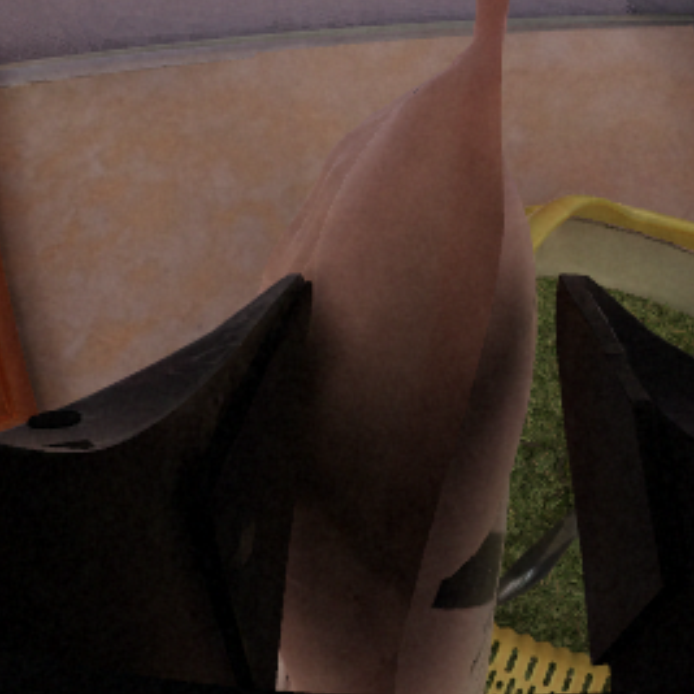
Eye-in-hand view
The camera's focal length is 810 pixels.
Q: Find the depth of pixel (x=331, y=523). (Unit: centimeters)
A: 13.5 centimeters
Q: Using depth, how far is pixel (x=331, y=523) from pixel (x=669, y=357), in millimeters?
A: 64 millimeters
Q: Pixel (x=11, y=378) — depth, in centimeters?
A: 55.8 centimeters
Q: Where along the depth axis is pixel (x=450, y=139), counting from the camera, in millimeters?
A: 105 millimeters
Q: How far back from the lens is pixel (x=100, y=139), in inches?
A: 25.7 inches
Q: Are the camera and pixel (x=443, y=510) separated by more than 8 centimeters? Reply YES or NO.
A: YES
